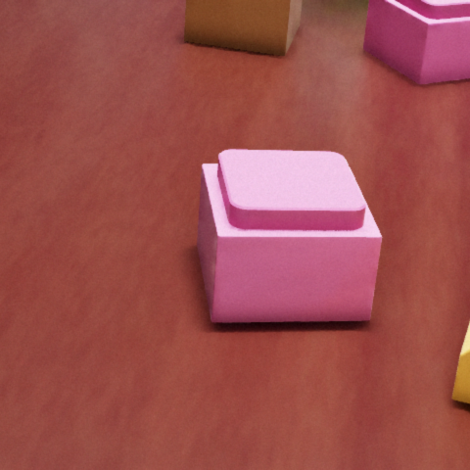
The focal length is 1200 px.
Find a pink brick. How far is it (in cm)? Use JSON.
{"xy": [273, 220], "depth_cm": 22.6}
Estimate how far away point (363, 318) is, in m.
0.24
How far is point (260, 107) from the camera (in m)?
0.33
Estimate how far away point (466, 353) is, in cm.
21.3
